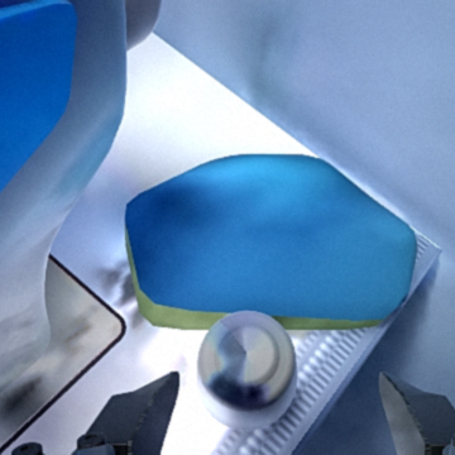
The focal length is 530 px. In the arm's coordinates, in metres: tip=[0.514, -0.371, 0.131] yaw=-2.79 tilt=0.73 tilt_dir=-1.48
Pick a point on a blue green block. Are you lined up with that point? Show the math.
Blue green block: at (224, 257)
Going straight down, the gripper lands at: (226, 443)
Gap right in the picture ≈ -0.013 m
Gap up in the picture ≈ 0.096 m
Picture right, in the arm's axes = (cos(yaw), sin(yaw)) = (cos(-2.79), sin(-2.79)) = (-0.939, -0.344)
Picture up, in the arm's axes = (-sin(yaw), cos(yaw)) = (0.344, -0.939)
Move = gap right × picture right + gap up × picture up = -0.013 × (-0.939, -0.344) + 0.096 × (0.344, -0.939) = (0.045, -0.086) m
Target = tip + move = (0.514, -0.371) + (0.045, -0.086) = (0.559, -0.457) m
Length of the move = √(0.045² + (-0.086)²) = 0.097 m
Lined up (within 0.02 m)? 0.097 ≥ 0.02, so no
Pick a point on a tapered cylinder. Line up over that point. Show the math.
Tapered cylinder: at (243, 389)
Going straight down, the gripper lands at: (226, 443)
Gap right in the picture ≈ -0.005 m, after correcting for the viewing angle (in raw pixels, the point is right of the landing spot)
Gap up in the picture ≈ 0.008 m
Picture right, in the arm's axes = (cos(yaw), sin(yaw)) = (cos(-2.79), sin(-2.79)) = (-0.939, -0.344)
Picture up, in the arm's axes = (-sin(yaw), cos(yaw)) = (0.344, -0.939)
Move = gap right × picture right + gap up × picture up = -0.005 × (-0.939, -0.344) + 0.008 × (0.344, -0.939) = (0.007, -0.006) m
Target = tip + move = (0.514, -0.371) + (0.007, -0.006) = (0.521, -0.377) m
Length of the move = √(0.007² + (-0.006)²) = 0.009 m
Lined up already (within 0.02 m)? 0.009 < 0.02, so yes
